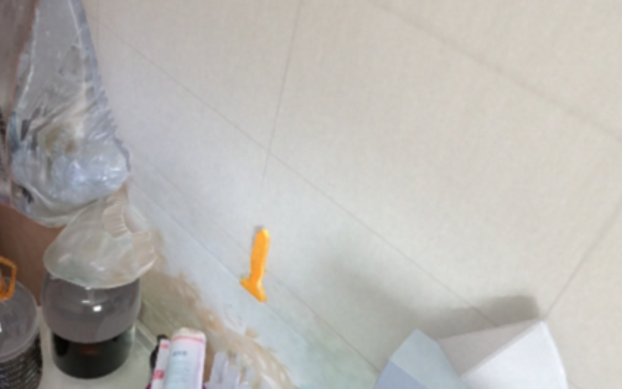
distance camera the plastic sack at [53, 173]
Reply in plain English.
The plastic sack at [53, 173] sits about 1.24 metres away.

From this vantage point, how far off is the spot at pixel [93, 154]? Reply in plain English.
I'd estimate 1.23 metres.

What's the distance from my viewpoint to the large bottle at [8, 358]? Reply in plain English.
It's 1.25 metres away.

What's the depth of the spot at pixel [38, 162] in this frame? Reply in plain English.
About 1.23 metres.

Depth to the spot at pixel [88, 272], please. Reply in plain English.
Close to 1.19 metres.

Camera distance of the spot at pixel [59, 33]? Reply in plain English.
It's 1.19 metres away.

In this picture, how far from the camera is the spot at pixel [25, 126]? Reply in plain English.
Estimated at 1.20 metres.

